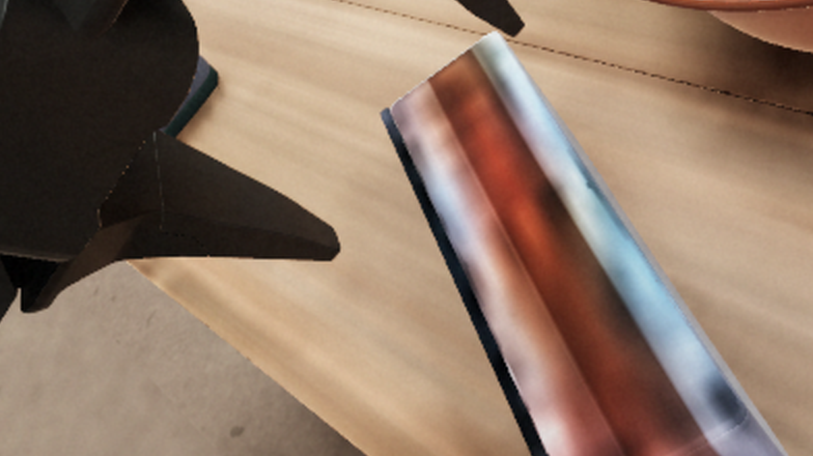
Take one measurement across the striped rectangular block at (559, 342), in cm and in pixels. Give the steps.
Actual span ≈ 4.4 cm
Endpoints: (500, 382), (665, 271)
Span in the image = √((665 − 500)² + (382 − 271)²) = 199 px
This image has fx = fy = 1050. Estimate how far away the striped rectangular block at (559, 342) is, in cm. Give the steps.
Depth = focal length × actual span / span in the image = 1050 × 4.4 / 199 = 23.2 cm
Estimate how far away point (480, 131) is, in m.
0.26
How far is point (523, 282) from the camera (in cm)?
23.0
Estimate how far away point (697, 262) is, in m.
0.27
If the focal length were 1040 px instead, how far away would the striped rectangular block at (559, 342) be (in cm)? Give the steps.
Depth = focal length × actual span / span in the image = 1040 × 4.4 / 199 = 23.0 cm
